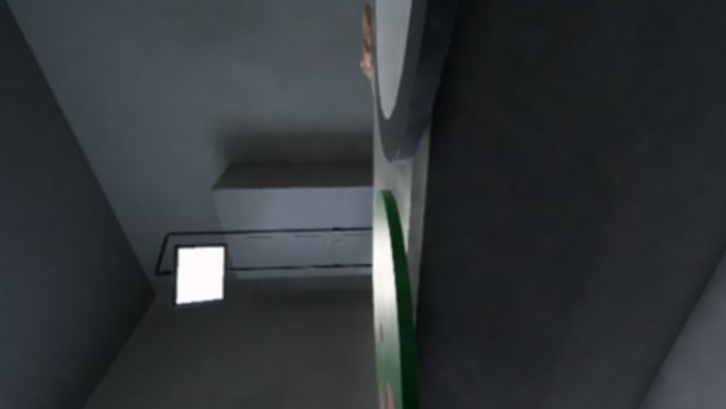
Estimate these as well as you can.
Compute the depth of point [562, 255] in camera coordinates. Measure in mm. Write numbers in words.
eighty-eight millimetres

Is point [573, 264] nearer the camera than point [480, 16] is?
no

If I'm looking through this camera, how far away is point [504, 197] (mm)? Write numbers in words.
eighty millimetres

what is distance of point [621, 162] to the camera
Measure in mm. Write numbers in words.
seventy-seven millimetres

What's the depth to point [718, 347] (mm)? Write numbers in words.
ninety-two millimetres

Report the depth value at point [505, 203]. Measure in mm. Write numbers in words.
eighty-one millimetres

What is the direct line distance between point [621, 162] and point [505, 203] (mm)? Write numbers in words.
thirty millimetres

